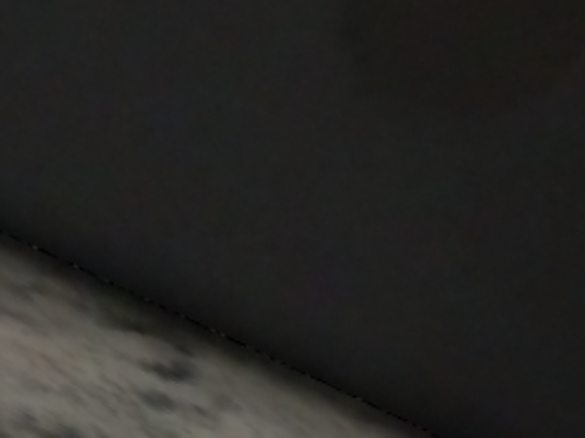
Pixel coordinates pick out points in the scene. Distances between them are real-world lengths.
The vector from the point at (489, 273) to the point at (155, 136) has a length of 0.031 m.
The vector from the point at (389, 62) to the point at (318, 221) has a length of 0.015 m.
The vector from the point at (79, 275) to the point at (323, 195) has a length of 0.021 m.
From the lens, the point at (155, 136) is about 0.314 m away.
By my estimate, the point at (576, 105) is 0.320 m from the camera.
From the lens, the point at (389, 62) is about 0.315 m away.
